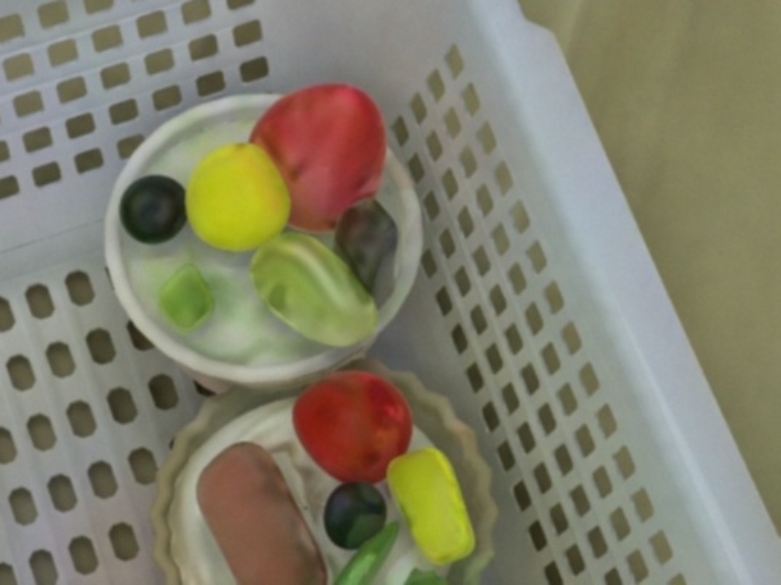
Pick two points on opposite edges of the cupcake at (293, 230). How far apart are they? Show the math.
Real size: about 7.1 cm
Edges: (115, 290), (413, 191)
Size in pixels = sqrt((413 - 115)^2 + (290 - 191)^2) = 314 px
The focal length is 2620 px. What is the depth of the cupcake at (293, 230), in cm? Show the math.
Depth = focal length * real size / size in pixels = 2620 * 7.1 / 314 = 59.2 cm
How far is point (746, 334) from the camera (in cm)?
63.9
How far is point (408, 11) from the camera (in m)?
0.58
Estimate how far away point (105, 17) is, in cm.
57.6
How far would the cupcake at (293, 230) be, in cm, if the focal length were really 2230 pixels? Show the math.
Depth = focal length * real size / size in pixels = 2230 * 7.1 / 314 = 50.4 cm
